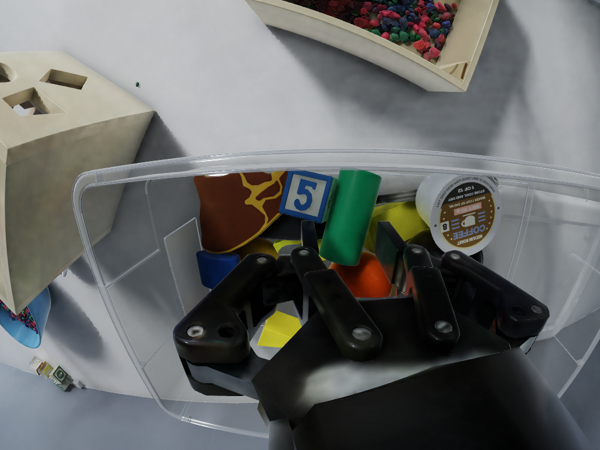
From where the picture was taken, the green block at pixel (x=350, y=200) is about 17.4 cm away.
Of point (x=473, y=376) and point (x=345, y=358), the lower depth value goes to point (x=473, y=376).
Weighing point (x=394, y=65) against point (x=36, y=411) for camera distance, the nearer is point (x=394, y=65).
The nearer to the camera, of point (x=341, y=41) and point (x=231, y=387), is point (x=231, y=387).
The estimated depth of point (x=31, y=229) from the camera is 12.3 cm.
